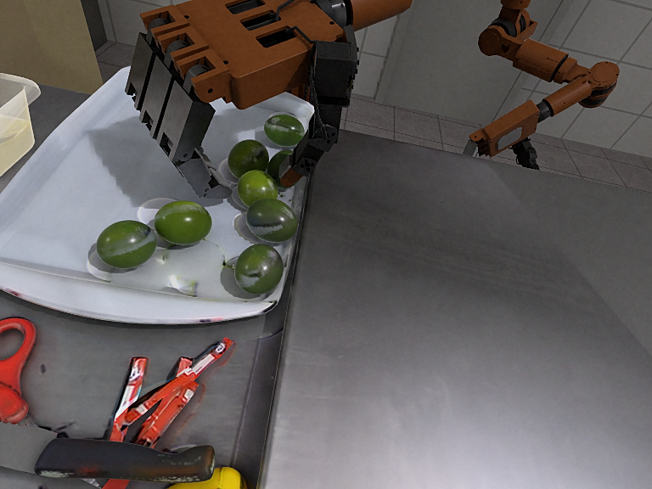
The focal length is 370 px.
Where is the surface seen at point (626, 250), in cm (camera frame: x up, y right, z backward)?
(-0.8, 40.0, -49.0)

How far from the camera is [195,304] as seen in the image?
0.344 metres

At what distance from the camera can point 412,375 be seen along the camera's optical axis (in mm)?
318

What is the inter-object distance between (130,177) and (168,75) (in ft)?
0.603

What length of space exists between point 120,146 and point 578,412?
1.957 ft

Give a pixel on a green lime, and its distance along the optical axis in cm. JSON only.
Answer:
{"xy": [125, 250], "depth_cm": 34.6}

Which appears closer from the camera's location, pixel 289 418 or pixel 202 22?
pixel 289 418

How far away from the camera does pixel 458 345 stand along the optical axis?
34.7 centimetres

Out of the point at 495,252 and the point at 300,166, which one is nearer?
the point at 300,166

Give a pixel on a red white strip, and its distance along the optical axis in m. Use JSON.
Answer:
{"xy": [137, 367], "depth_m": 0.318}

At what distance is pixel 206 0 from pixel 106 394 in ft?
1.210

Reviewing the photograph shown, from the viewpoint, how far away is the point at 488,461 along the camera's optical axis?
0.284 metres

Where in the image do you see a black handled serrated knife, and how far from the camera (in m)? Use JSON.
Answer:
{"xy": [75, 454], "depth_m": 0.257}

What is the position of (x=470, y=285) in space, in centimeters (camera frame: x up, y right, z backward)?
(-4.5, 15.7, -39.8)

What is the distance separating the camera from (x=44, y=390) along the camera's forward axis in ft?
0.969

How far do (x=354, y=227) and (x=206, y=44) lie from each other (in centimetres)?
23.1

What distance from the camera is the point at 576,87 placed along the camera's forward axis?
0.864 m

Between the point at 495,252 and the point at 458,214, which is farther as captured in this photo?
the point at 458,214

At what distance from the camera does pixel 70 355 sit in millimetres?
316

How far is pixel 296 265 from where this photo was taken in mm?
374
